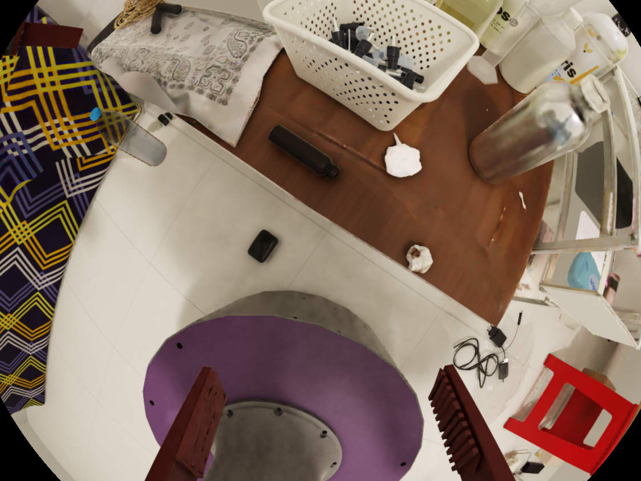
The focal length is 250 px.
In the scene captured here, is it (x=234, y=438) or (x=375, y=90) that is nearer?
(x=375, y=90)

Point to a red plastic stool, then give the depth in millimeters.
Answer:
(562, 374), 515 millimeters

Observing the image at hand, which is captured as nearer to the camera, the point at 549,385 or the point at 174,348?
the point at 174,348

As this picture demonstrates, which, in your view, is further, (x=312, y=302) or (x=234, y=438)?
(x=312, y=302)

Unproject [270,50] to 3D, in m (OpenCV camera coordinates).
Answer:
(-0.069, -0.256, 0.268)

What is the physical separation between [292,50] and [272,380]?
456mm

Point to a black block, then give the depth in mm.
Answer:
(259, 248), 638 mm

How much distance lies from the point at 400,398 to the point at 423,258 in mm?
271

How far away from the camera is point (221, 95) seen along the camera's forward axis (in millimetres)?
258

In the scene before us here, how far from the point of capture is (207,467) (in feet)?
1.13

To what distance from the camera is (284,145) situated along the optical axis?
0.840ft

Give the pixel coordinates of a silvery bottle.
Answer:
(539,141)

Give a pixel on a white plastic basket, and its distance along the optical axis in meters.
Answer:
(271, 12), 0.183 meters

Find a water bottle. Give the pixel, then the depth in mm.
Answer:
(124, 137), 477 mm

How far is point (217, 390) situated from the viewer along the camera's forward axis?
3.47 inches

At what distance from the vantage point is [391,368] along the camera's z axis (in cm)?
35.4

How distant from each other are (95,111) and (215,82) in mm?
433

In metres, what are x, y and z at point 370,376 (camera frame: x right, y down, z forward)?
(0.079, 0.217, 0.354)

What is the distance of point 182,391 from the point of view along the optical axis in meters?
0.35

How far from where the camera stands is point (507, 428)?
1.935 ft

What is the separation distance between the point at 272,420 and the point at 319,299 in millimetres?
289

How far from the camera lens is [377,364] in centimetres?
35.5
